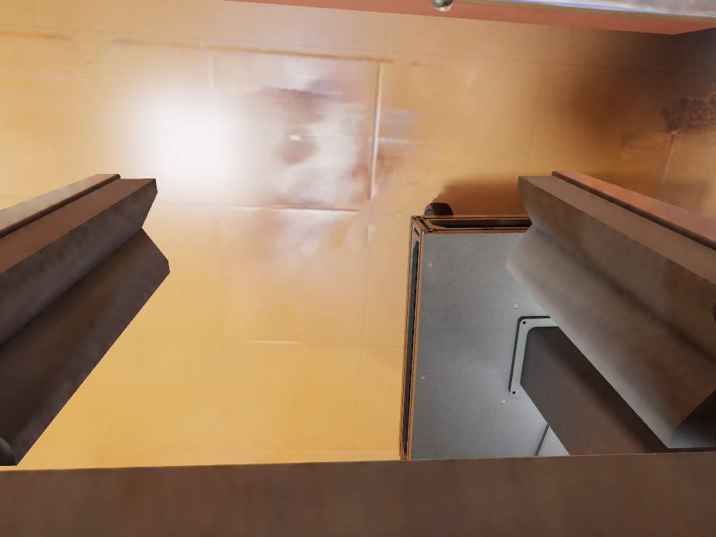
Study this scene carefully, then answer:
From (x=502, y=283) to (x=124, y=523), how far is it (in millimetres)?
924

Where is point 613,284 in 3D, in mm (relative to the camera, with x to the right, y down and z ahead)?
(40, 3, 75)

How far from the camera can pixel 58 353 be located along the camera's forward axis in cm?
6.3

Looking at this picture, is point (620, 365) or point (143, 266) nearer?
point (620, 365)

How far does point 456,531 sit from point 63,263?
0.204ft

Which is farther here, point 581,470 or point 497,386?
point 497,386

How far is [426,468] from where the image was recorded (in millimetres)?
25

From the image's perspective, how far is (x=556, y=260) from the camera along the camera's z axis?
0.296 feet

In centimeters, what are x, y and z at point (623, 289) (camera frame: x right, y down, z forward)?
(4.0, 0.3, 7.2)

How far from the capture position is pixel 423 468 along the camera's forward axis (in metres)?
0.025

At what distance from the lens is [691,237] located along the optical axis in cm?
6.3

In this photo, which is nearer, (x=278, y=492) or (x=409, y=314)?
(x=278, y=492)

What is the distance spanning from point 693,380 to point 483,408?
3.303 feet

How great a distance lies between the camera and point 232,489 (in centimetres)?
2.3

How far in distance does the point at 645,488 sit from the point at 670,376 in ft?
0.141

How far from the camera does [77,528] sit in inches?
0.84

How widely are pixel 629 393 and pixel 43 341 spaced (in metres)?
0.079

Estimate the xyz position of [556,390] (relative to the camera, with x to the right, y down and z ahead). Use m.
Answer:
(0.340, 0.209, 0.818)

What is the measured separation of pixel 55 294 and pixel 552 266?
0.276 ft

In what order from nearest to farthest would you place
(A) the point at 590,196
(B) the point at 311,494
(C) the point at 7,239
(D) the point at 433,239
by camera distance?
(B) the point at 311,494 → (C) the point at 7,239 → (A) the point at 590,196 → (D) the point at 433,239

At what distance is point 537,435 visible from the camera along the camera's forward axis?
103.3 cm

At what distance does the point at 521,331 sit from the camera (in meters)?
0.926

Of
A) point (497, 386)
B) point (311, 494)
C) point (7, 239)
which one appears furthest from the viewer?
point (497, 386)
